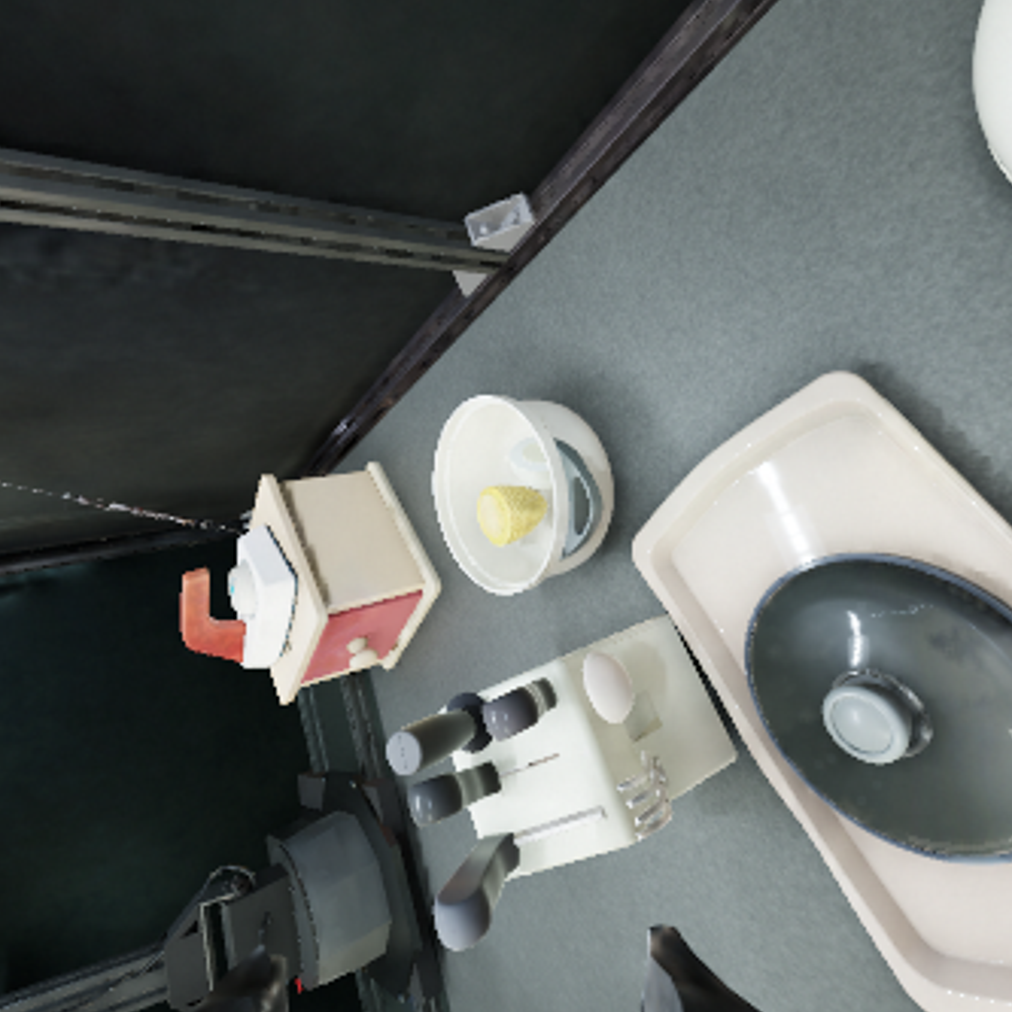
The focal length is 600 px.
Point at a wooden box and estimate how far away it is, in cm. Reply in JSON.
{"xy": [357, 594], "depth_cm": 47.8}
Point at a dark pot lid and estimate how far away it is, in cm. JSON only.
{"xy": [922, 721], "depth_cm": 21.4}
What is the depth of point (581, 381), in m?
0.360
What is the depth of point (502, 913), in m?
0.480
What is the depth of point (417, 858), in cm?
59.1
